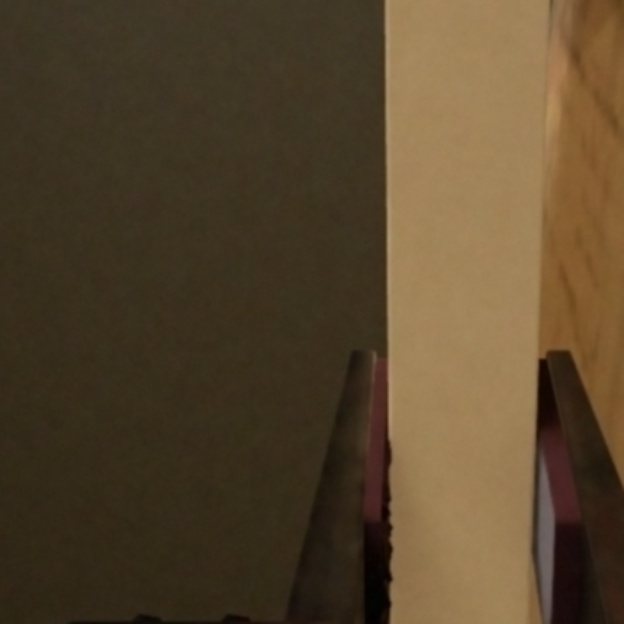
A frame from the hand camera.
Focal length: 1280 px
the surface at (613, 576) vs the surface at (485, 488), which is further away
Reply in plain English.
The surface at (485, 488) sits farther back.

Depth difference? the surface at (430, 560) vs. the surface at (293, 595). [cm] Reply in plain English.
3.8 cm more distance.

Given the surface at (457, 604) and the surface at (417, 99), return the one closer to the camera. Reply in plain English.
That would be the surface at (417, 99).

